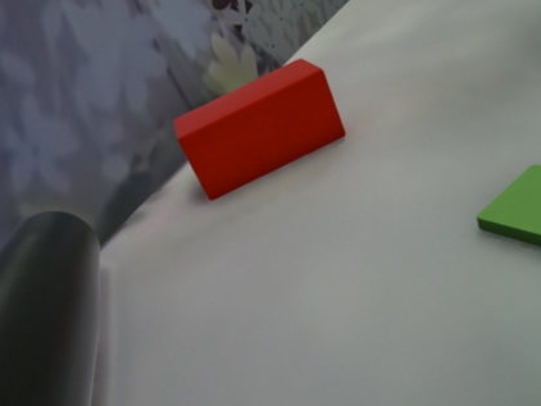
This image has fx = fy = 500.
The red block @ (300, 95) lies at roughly 19 cm from the camera.
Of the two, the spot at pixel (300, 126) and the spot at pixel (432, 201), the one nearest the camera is the spot at pixel (432, 201).
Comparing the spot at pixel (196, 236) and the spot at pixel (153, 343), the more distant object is the spot at pixel (196, 236).
